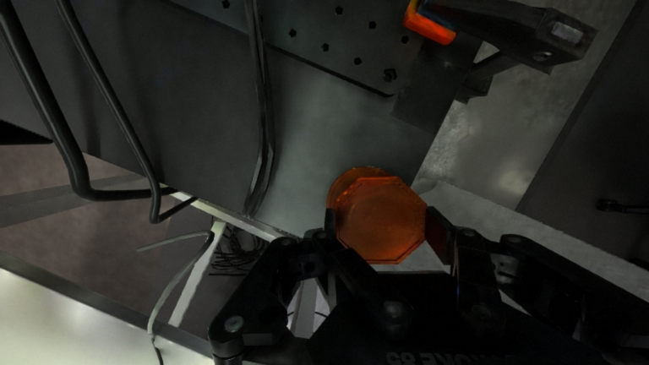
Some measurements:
[request] The spot at (330, 339) further away than the thick black cable located at (49, 106)? Return a boolean.
[reply] false
[request] From where the camera sits, does the spot at (516, 313) lie nearer than the spot at (215, 41)? Return a boolean.
[reply] true
[request] Find the depth of the spot at (420, 276). Answer in a sentence.
[reply] I'd estimate 3.7 inches.
[request] Is the spot at (428, 104) nearer the camera than the spot at (233, 257) is? Return a boolean.
[reply] true
[request] how far is it the spot at (233, 257) to the thick black cable located at (49, 106)
Answer in a sentence.
[reply] The distance is about 43.0 inches.
[request] Less than 5 inches from the camera: is that where the spot at (419, 38) is? Return a boolean.
[reply] false
[request] Work out how far the spot at (516, 313) is from the spot at (420, 276). Answer in a sentence.
[reply] I'd say 1.2 inches.
